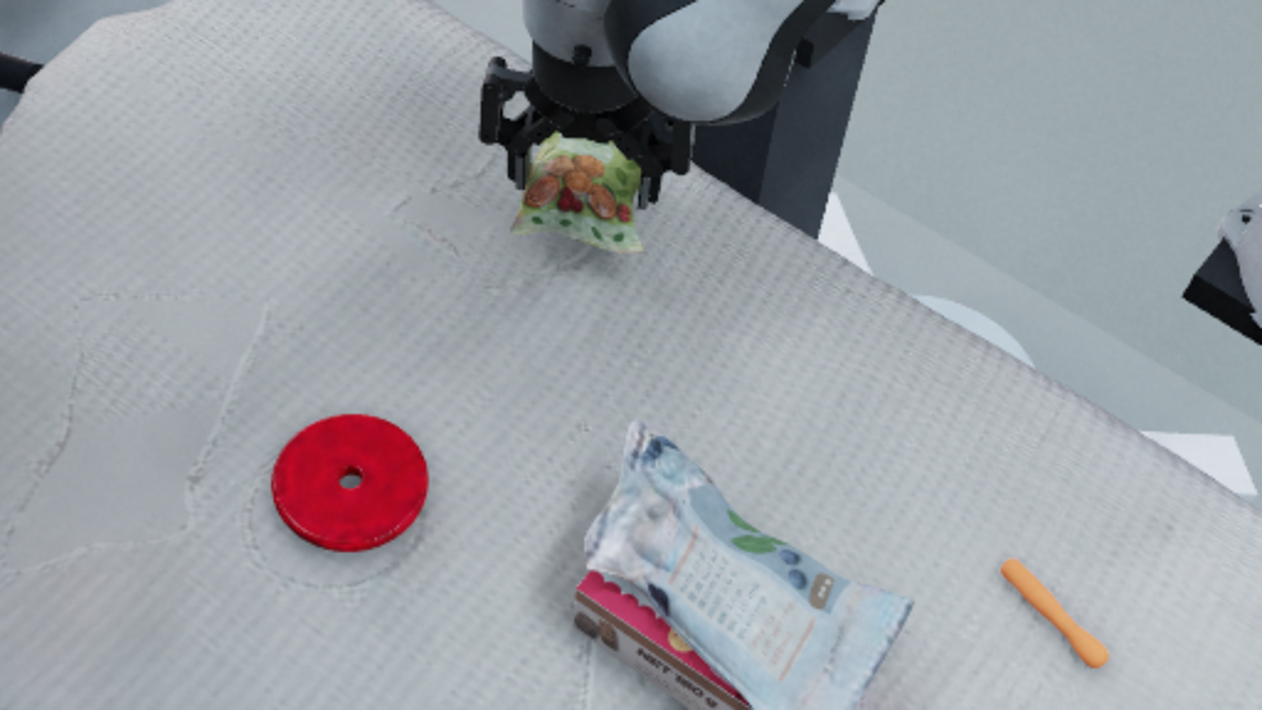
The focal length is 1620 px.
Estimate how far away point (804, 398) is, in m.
1.078
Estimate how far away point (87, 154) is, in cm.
115.6
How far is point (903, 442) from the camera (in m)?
1.063
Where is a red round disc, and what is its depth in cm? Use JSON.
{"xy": [385, 464], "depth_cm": 101.3}
